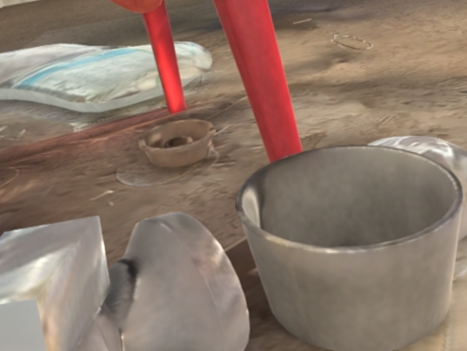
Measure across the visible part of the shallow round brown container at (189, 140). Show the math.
Actual size ≈ 13.5 cm
Opposite edges: (145, 151), (214, 134)
Apparent size = √((214 - 145)² + (151 - 134)²) = 71 px
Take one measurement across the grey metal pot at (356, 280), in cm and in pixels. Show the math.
Actual size ≈ 20.0 cm
Opposite edges: (249, 247), (456, 247)
Apparent size = 456 - 249 = 207 px
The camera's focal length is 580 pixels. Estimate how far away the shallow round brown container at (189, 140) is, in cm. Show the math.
Distance = focal length · actual size / apparent size = 580 · 13.5 / 71 = 110.3 cm
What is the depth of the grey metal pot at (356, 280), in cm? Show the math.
Distance = focal length · actual size / apparent size = 580 · 20.0 / 207 = 56.0 cm
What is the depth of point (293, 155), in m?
0.746
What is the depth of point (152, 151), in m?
1.086
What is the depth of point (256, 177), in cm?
71.3
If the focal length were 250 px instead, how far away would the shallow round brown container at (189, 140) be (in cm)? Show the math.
Distance = focal length · actual size / apparent size = 250 · 13.5 / 71 = 47.5 cm
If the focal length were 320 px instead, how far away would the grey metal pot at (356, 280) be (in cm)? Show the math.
Distance = focal length · actual size / apparent size = 320 · 20.0 / 207 = 30.9 cm
